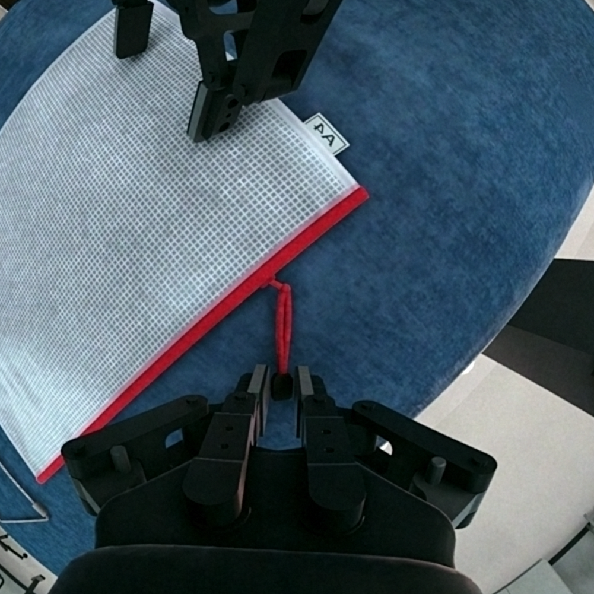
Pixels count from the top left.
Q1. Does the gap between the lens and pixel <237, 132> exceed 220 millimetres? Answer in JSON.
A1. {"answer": false}

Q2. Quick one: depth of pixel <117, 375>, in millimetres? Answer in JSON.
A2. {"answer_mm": 152}

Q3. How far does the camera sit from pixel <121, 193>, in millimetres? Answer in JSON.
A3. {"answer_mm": 140}

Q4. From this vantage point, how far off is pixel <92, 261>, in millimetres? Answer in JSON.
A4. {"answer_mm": 145}

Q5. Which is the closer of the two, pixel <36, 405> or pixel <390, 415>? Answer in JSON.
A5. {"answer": "pixel <390, 415>"}

